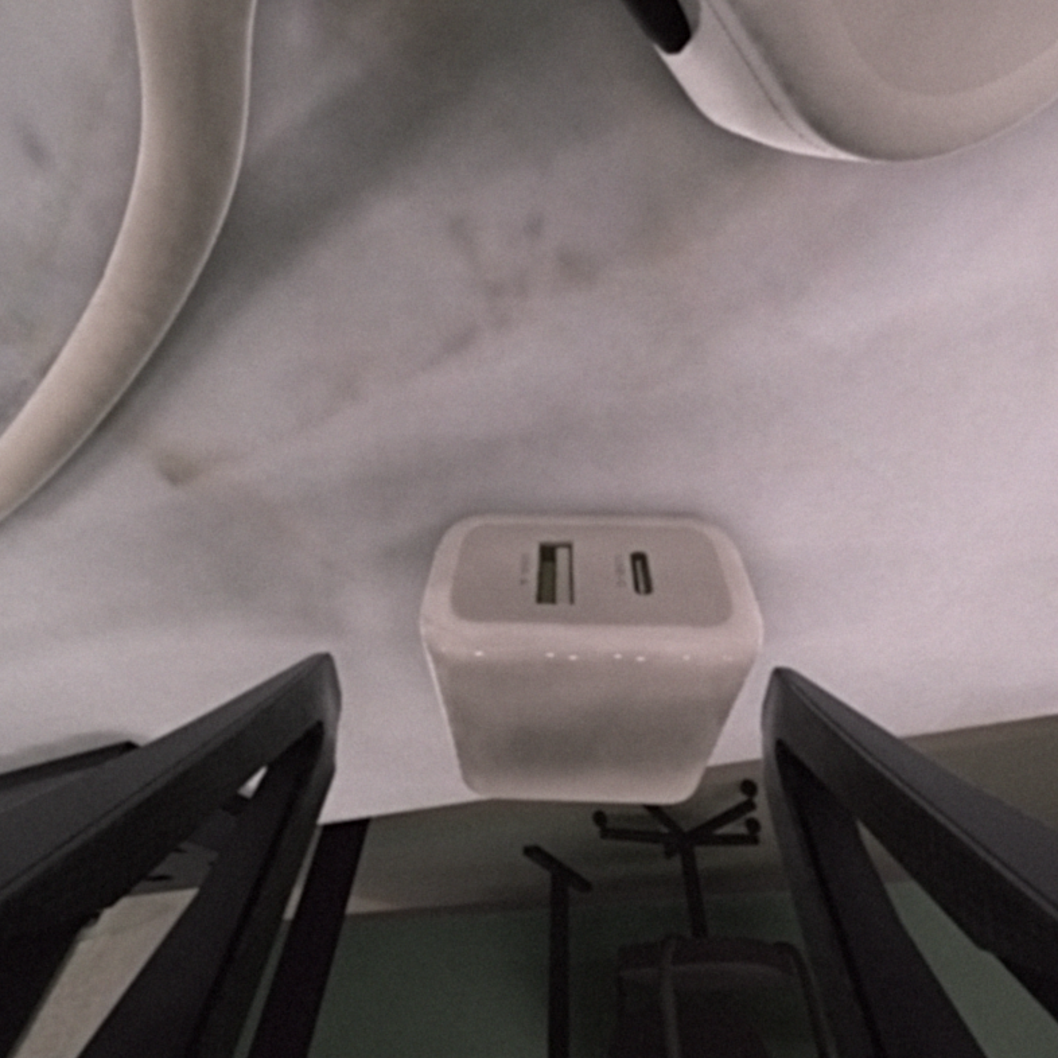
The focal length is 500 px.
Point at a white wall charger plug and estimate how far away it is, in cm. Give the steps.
Pixel: (572, 619)
Opposite edges: (426, 656), (754, 661)
Size in pixels = sqrt((754 - 426)**2 + (661 - 656)**2) = 328 px
True size ~ 4.2 cm
Distance = focal length * true size / size in pixels = 500 * 4.2 / 328 = 6.4 cm
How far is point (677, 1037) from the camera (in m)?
1.270
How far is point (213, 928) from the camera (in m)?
0.070
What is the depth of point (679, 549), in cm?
7.6
